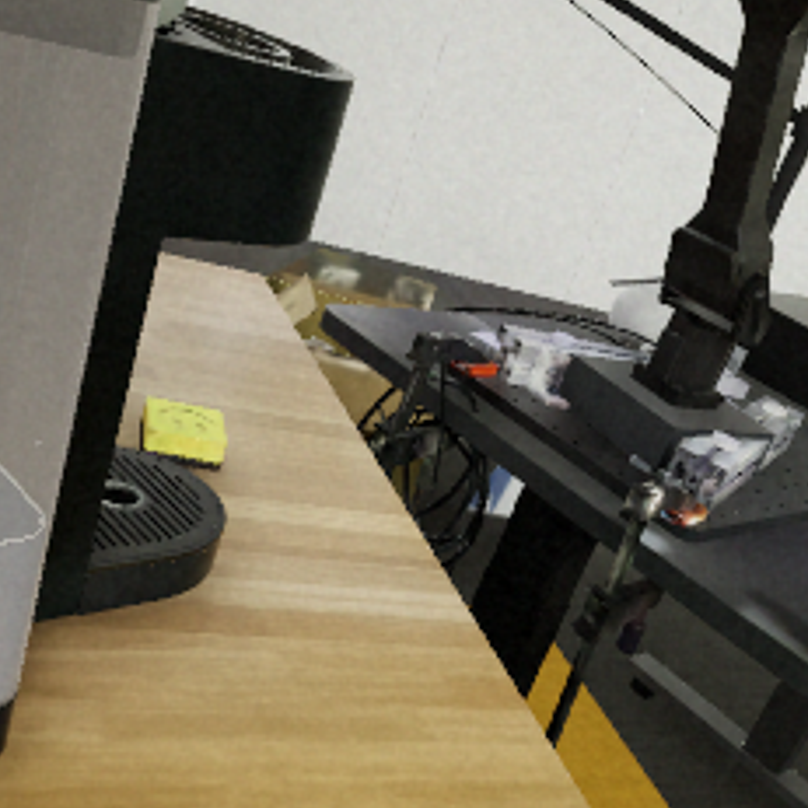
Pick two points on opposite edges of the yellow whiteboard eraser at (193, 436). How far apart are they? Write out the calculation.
Actual size ≈ 5.5 cm
Opposite edges: (140, 425), (226, 443)
Size in the image = √((226 − 140)² + (443 − 425)²) = 88 px
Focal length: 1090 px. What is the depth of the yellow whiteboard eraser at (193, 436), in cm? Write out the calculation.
Depth = focal length × actual size / size in the image = 1090 × 5.5 / 88 = 68.1 cm
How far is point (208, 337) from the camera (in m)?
0.92
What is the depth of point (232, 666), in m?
0.55
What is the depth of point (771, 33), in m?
0.78
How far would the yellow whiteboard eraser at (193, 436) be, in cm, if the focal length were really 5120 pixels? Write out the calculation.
Depth = focal length × actual size / size in the image = 5120 × 5.5 / 88 = 320.0 cm
